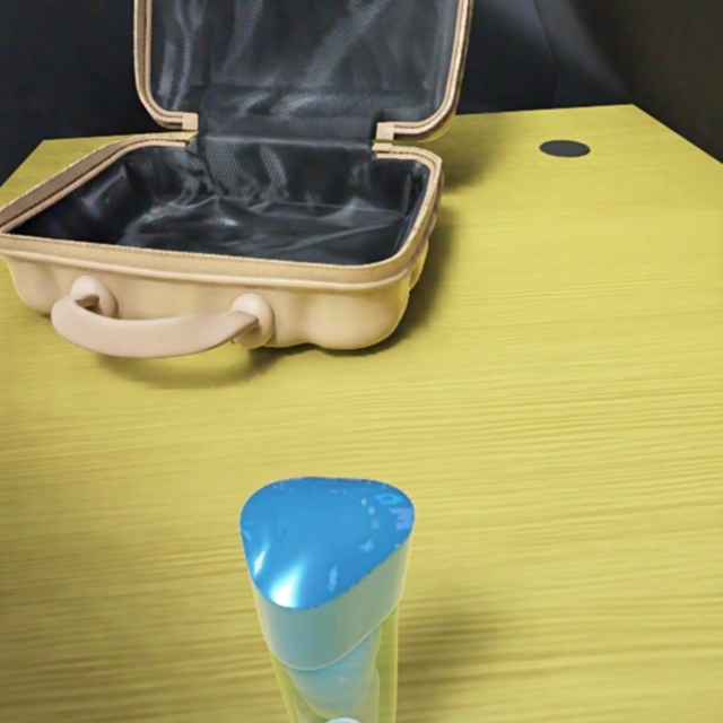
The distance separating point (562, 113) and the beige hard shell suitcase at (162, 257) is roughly 64.0 cm.
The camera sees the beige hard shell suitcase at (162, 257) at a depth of 41.1 cm.
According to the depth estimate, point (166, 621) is 28.4 cm from the camera.
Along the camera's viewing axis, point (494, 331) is 45.2 cm out.
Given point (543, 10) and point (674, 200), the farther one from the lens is point (543, 10).
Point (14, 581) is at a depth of 30.3 cm.
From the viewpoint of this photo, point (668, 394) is 39.3 cm away.
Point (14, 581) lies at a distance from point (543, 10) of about 102.2 cm.
